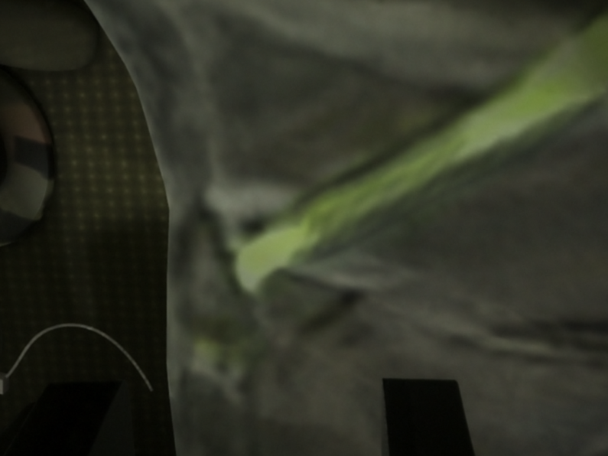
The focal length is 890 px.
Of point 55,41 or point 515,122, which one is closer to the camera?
point 515,122

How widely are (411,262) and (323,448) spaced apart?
0.179 feet

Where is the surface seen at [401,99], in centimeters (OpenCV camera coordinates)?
(1.7, -2.2, 15.1)

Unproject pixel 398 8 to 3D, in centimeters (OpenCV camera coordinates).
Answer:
(1.6, -3.6, 14.6)

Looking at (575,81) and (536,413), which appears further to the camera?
(536,413)

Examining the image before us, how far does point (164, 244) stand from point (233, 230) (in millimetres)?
1188

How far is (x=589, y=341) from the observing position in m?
0.16

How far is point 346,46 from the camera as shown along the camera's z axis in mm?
152

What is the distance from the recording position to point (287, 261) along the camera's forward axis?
17.6 cm

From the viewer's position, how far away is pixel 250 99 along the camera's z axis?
0.532ft

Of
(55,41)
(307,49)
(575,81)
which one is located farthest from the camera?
(55,41)

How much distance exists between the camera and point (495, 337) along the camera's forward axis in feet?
0.55

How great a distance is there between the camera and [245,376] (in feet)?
0.62

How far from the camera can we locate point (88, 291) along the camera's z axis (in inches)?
55.15

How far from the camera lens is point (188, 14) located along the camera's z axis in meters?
0.16

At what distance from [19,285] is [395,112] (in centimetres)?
135.7

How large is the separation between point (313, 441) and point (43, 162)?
3.939 ft
